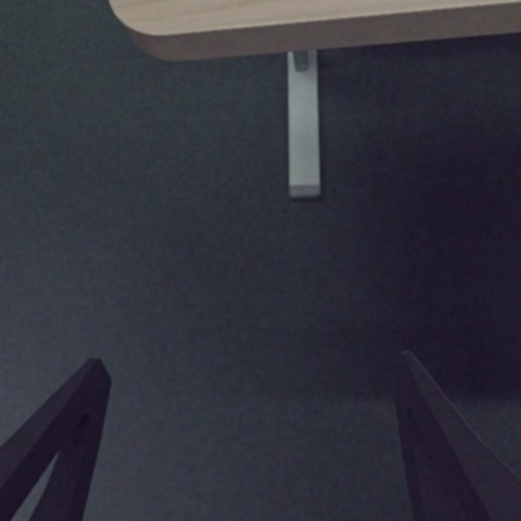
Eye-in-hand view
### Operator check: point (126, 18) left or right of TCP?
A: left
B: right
A: left

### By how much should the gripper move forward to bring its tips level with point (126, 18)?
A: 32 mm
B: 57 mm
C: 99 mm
C: 99 mm

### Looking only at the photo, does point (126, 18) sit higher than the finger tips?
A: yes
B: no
A: yes

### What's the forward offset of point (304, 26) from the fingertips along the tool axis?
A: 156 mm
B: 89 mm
B: 89 mm

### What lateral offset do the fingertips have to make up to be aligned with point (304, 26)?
right by 18 mm

